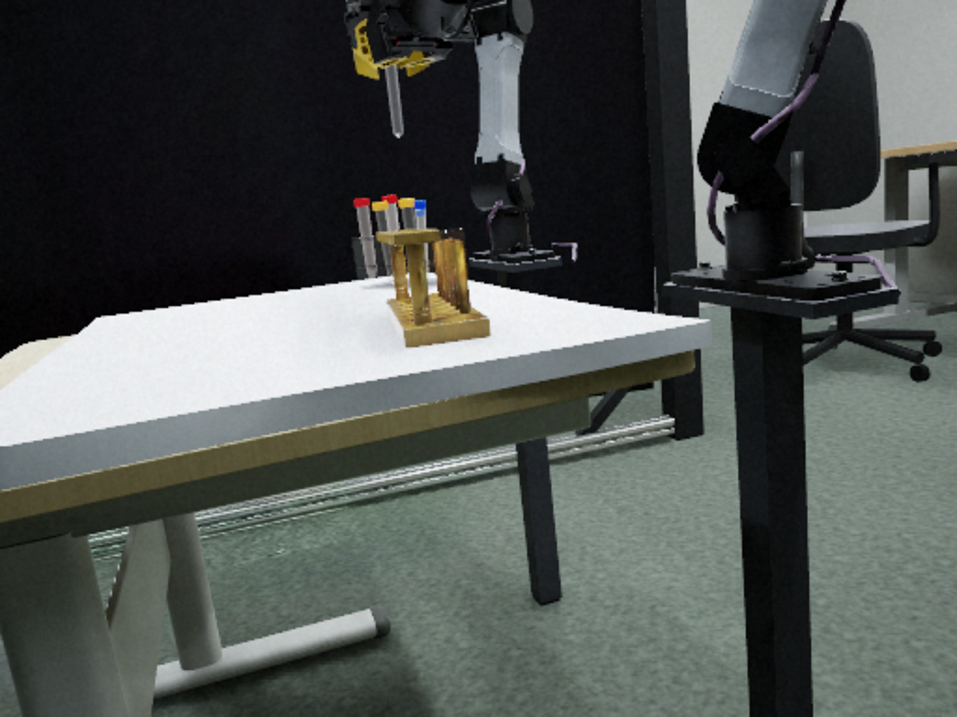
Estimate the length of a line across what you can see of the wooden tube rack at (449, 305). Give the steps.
Actual size ≈ 8.6 cm
Edge pixels: (425, 229), (442, 343)
Size in the image = sqrt((442 - 425)^2 + (343 - 229)^2) = 115 px
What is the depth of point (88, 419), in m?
0.465
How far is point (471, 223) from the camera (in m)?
2.082
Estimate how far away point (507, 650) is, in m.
1.236
